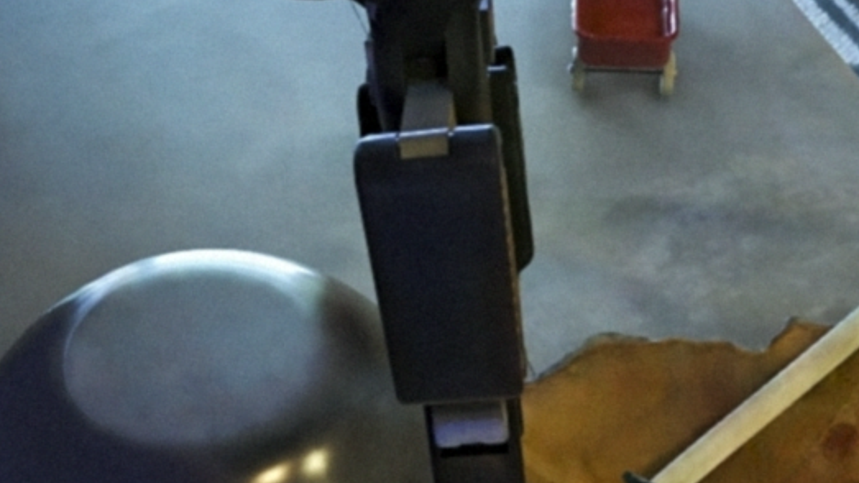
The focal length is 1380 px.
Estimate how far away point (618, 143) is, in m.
0.65
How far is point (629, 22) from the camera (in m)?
0.67
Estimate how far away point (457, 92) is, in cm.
27.1
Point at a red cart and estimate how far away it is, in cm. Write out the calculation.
Location: (643, 27)
Endpoints: (573, 30), (677, 34)
Apparent size = sqrt((677 - 573)^2 + (34 - 30)^2) = 104 px
True size ≈ 4.8 cm
Depth = focal length * true size / apparent size = 1380 * 4.8 / 104 = 63.7 cm
